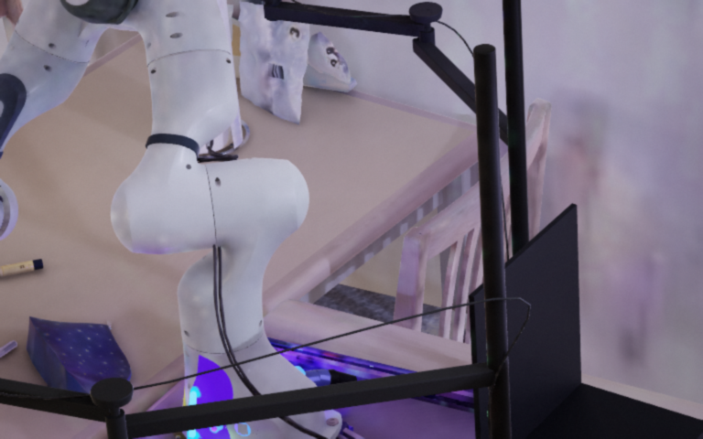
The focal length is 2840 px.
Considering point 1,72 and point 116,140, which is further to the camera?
point 116,140

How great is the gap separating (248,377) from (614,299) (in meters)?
1.141

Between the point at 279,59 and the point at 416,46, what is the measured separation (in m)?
0.798

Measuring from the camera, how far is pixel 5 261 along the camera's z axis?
4.415 metres

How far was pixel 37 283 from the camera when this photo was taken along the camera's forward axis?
14.282 feet

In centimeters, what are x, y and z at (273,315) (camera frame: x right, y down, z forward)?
(-11.4, 14.1, 414.8)

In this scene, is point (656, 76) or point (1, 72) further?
point (656, 76)

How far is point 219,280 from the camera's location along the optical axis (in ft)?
11.919

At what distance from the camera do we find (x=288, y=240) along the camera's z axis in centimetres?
441.4

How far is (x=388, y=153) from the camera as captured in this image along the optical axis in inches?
182.45

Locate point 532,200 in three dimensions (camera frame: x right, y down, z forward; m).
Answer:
(0.294, -0.030, 4.622)

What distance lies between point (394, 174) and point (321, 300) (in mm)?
374

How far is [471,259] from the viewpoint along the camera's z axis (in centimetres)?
439.1

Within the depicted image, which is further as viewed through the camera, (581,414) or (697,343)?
(697,343)

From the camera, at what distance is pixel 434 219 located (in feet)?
13.916

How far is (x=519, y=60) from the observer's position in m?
3.663

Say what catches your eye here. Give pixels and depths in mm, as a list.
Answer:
- yellow cylinder (13, 269): 4369 mm
- crumpled bag (278, 79): 4749 mm

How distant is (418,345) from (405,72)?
83.1cm
